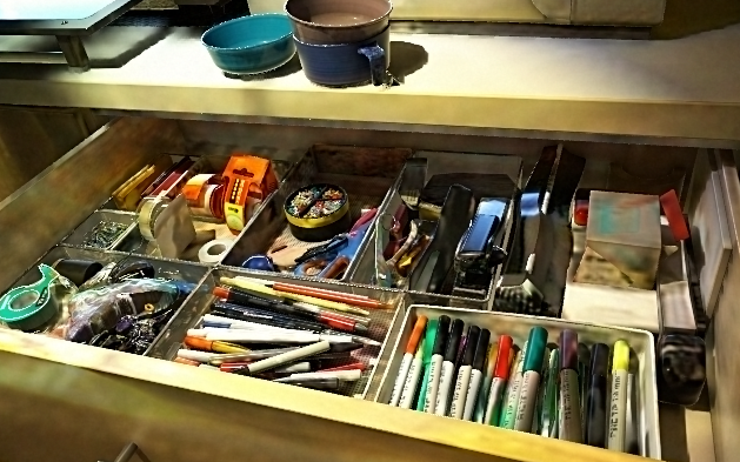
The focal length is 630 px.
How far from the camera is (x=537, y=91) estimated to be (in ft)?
2.052

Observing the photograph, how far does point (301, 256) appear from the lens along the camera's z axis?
0.757 metres

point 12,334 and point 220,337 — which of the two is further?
point 220,337

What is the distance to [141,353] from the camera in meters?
0.661

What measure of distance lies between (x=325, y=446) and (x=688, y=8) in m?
0.677

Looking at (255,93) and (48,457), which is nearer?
(48,457)

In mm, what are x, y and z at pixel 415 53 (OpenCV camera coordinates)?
(54, -210, 741)

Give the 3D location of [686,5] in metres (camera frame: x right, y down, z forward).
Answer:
(0.388, -0.277, 0.768)

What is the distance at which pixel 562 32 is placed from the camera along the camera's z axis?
722mm

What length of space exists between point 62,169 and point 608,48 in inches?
26.10

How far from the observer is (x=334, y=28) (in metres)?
0.634

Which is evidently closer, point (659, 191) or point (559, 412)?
point (559, 412)

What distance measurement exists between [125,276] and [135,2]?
1.253 ft

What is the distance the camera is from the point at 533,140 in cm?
81.0

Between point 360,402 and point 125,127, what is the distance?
63.2cm

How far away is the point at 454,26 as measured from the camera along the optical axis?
0.767m

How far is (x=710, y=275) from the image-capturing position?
0.569 m
